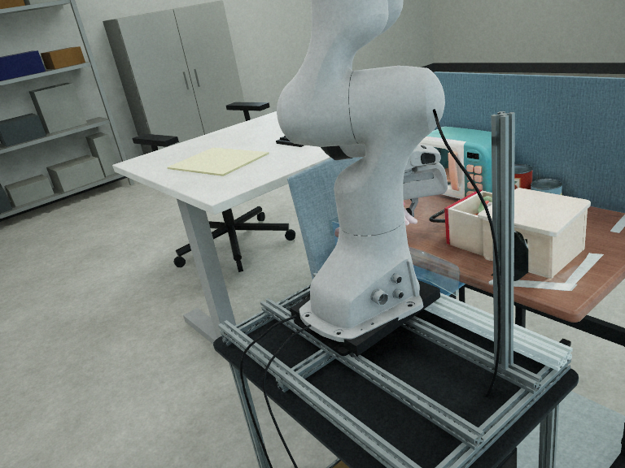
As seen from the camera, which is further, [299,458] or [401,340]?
[299,458]

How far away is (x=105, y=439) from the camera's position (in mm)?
1678

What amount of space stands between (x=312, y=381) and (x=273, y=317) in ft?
0.60

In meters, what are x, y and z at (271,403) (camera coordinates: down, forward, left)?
(0.553, 1.708, 0.134)

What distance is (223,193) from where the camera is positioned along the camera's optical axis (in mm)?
1448

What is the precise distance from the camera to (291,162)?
161.2cm

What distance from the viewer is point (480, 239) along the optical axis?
103.2 cm

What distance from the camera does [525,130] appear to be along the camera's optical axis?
1.22 meters

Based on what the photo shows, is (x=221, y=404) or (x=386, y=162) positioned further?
(x=221, y=404)

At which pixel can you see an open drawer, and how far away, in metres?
[469, 231], 1.048 metres

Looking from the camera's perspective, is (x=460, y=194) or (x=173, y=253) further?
(x=173, y=253)

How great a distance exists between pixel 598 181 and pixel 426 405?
0.72 metres

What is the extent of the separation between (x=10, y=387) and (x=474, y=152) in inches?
74.54

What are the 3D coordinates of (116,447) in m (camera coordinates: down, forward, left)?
(0.669, 1.642, 0.613)

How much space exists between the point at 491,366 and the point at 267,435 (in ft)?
3.28

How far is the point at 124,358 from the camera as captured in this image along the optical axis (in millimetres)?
2061

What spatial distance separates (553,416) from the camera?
784 mm

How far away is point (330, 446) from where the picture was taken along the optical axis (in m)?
0.72
